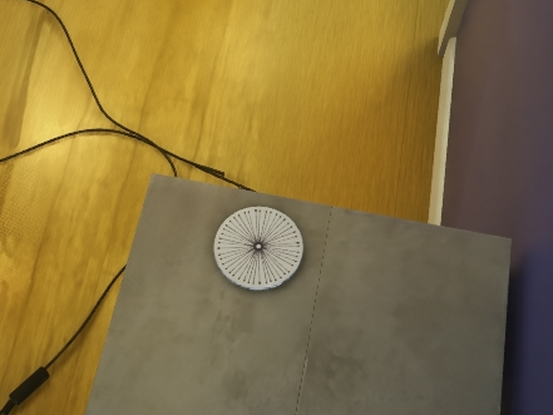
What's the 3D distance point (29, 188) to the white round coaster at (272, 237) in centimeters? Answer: about 103 cm
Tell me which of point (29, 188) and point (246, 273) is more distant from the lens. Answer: point (29, 188)
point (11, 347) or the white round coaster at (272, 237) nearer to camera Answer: the white round coaster at (272, 237)
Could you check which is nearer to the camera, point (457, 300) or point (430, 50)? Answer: point (457, 300)
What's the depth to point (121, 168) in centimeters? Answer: about 190 cm
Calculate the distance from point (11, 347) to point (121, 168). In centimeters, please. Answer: about 45 cm
